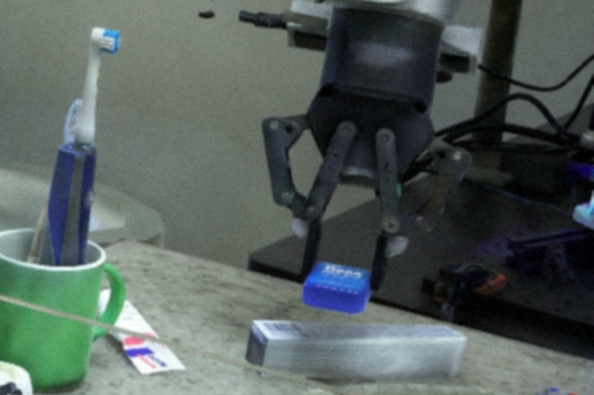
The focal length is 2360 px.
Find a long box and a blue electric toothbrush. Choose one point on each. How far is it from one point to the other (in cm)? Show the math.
Long box: pixel (326, 347), depth ≈ 156.8 cm
Blue electric toothbrush: pixel (69, 165), depth ≈ 146.0 cm
Difference in the image plane ≈ 20.7 cm
Depth difference = 156.8 - 146.0 = 10.8 cm
Total distance = √(difference in the image plane² + depth difference²) = √(20.7² + 10.8²) = 23.3 cm
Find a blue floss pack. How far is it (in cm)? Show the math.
Location: (335, 282)
Opposite edges: (305, 282), (370, 294)
Size in the image = √((370 - 305)² + (294 - 282)²) = 66 px
True size ≈ 4.4 cm
Depth = focal length × true size / size in the image = 2360 × 4.4 / 66 = 157.3 cm
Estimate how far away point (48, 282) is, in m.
1.463
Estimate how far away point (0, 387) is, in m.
1.372
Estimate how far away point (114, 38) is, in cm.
143.3
